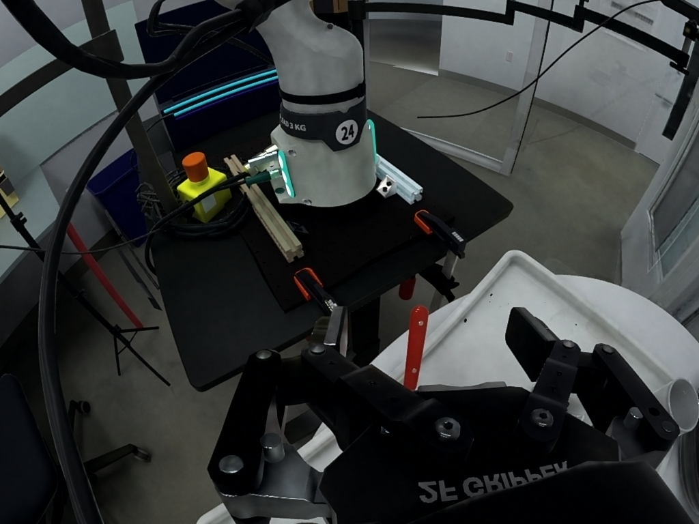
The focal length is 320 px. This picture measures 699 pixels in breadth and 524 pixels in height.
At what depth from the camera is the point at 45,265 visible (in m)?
0.062

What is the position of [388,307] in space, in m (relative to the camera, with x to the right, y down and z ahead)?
(0.160, 0.189, 1.312)

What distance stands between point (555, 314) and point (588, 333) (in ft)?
0.230

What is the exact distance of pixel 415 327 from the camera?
0.289 meters

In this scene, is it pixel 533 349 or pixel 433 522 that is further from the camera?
pixel 533 349

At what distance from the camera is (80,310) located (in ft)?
4.356

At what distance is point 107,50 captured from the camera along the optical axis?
261mm

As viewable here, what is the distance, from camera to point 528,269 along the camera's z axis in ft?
1.611

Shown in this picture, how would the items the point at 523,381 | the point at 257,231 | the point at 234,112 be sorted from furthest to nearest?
the point at 234,112 > the point at 257,231 > the point at 523,381

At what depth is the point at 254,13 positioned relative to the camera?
93mm

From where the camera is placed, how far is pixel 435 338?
1.345 feet

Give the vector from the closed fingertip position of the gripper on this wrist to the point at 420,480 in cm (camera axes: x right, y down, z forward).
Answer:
(-2.5, 2.1, -10.6)

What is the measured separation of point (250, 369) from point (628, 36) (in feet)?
2.279

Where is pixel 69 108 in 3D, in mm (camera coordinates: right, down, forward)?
(-1416, -780, 1040)

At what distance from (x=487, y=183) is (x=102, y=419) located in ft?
7.957

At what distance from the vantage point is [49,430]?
0.886 meters

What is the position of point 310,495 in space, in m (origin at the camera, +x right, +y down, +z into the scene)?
(-0.009, 0.055, 0.061)

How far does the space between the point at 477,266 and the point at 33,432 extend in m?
1.866

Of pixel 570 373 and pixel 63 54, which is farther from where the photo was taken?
pixel 570 373

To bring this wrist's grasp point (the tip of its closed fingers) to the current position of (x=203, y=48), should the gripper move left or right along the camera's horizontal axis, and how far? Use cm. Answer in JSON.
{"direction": "left", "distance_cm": 9.8}

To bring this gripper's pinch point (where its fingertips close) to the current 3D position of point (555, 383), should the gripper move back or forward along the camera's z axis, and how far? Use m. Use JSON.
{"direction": "back", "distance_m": 0.087}

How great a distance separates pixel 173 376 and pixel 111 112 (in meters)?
1.416

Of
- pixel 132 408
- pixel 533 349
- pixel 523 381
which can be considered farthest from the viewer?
pixel 132 408

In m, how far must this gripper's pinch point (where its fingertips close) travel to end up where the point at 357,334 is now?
0.506

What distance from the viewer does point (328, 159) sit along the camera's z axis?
40.6cm

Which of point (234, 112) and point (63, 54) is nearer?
point (63, 54)

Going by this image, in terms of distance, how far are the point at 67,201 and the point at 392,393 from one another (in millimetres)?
114
